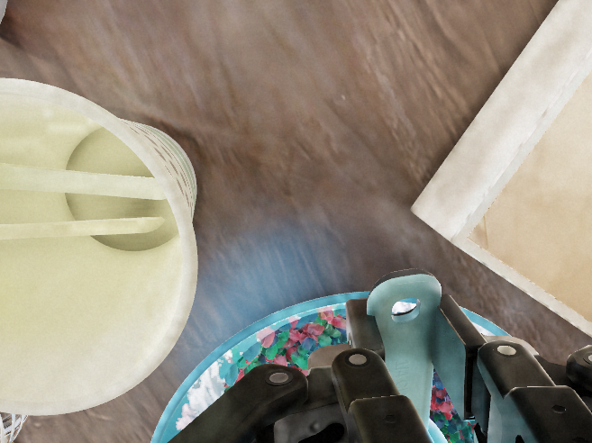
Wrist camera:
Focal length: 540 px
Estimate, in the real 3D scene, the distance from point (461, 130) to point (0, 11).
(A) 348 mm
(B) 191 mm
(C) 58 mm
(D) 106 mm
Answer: (B)
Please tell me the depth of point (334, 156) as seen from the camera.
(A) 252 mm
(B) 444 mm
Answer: (A)
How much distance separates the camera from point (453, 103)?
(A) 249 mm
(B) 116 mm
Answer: (A)
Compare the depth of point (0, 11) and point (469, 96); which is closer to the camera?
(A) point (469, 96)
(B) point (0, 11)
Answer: (B)
